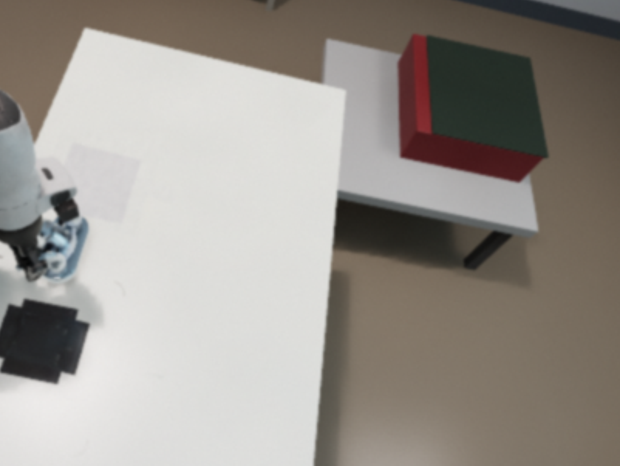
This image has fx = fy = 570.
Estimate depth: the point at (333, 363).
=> About 180 centimeters from the camera.
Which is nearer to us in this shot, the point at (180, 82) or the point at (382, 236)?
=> I'd say the point at (180, 82).
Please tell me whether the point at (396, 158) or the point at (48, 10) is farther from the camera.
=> That's the point at (48, 10).
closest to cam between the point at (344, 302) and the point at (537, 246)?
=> The closer one is the point at (344, 302).
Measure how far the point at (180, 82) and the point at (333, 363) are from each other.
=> Best guess: 98 centimeters.
